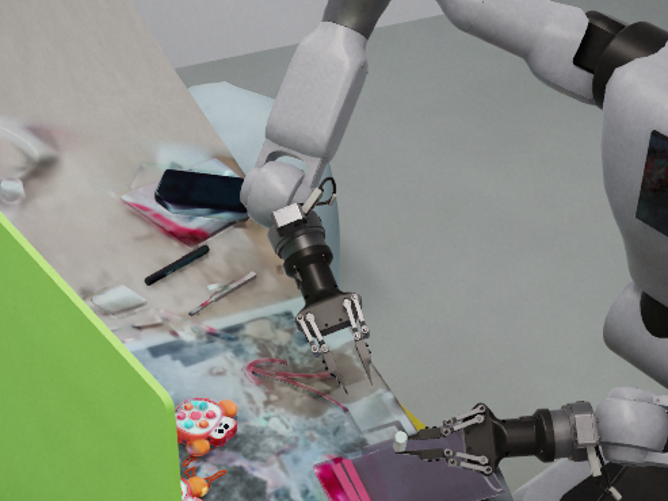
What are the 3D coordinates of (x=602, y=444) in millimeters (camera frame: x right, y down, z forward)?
(341, 247, 1679)

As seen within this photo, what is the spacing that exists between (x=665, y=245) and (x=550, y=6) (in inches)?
14.41

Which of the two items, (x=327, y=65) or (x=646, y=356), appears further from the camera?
(x=646, y=356)

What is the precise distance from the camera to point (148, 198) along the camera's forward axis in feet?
7.719

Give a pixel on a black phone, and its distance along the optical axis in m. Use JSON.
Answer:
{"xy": [218, 191], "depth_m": 2.334}

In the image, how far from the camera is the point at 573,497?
2.381 metres

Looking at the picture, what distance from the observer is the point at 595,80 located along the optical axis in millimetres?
1791

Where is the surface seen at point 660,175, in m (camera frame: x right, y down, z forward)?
(0.422, -0.097, 1.702)

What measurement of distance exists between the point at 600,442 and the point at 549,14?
1.923ft

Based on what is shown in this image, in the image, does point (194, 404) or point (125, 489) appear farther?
point (194, 404)

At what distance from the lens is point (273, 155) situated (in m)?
1.817

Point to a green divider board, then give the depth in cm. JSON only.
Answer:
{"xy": [44, 397], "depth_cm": 142.7}

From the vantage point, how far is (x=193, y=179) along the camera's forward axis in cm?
236.3

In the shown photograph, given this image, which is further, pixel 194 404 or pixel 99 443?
pixel 194 404

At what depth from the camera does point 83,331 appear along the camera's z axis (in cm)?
123.1

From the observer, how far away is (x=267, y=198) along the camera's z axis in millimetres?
1769

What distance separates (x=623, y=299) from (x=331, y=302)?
489 mm

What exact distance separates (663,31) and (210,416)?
83.3cm

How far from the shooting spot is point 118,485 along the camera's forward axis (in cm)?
133.0
